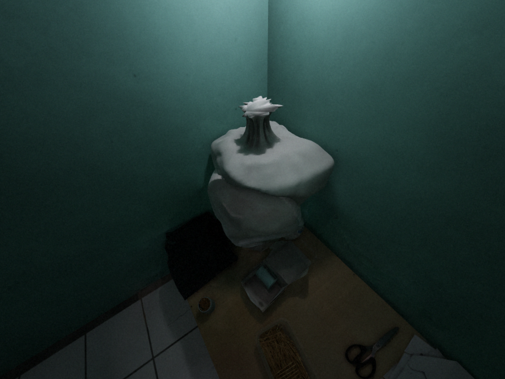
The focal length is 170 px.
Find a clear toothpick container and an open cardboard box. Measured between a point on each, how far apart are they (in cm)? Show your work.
Clear toothpick container: at (314, 377), depth ≈ 46.4 cm
Open cardboard box: at (290, 264), depth ≈ 61.9 cm
Offset across the image ≈ 25.7 cm
Depth offset = 61.9 - 46.4 = 15.5 cm
Distance = √(offset across the image² + depth offset²) = √(25.7² + 15.5²) = 30.0 cm
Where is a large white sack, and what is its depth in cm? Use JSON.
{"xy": [254, 153], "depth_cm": 44.8}
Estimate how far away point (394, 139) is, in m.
0.34
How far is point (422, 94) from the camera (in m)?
0.28
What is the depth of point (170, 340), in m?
0.81
